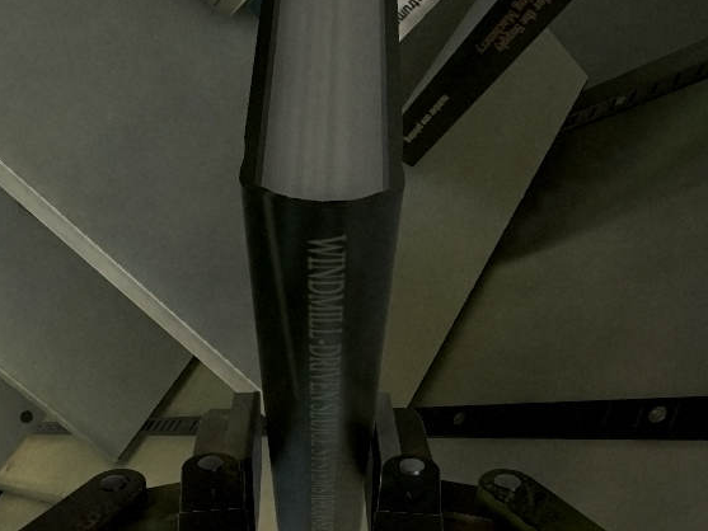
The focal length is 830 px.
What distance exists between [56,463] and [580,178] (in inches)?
23.27

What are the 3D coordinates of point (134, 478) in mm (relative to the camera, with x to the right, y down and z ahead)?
(-44, 42, 164)

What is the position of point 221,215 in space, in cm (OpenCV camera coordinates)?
(-5.9, -2.2, 36.4)

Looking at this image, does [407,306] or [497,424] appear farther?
[407,306]

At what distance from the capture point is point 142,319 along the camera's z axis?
2.241ft

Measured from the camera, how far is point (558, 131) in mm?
506

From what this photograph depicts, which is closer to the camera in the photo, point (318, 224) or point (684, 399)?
point (318, 224)

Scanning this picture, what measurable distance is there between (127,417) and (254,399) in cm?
49.2

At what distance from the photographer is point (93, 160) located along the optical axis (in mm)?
335

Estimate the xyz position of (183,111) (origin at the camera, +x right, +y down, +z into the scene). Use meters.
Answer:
(-0.076, -0.069, 0.363)

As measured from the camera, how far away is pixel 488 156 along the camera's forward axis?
0.467 metres

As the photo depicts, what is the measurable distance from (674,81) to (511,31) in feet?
0.576

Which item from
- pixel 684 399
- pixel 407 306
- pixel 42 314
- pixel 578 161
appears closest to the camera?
pixel 684 399

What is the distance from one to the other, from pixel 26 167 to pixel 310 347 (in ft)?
0.710

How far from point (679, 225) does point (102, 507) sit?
292 mm

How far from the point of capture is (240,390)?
37.1cm

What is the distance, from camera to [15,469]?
0.903 m

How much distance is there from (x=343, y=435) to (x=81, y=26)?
0.794ft

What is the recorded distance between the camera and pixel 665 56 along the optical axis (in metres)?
0.494

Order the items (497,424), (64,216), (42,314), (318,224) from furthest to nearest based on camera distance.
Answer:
1. (42,314)
2. (497,424)
3. (64,216)
4. (318,224)

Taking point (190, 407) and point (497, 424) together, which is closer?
point (497, 424)

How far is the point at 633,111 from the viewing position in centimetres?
47.3

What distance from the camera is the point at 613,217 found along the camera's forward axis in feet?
1.343
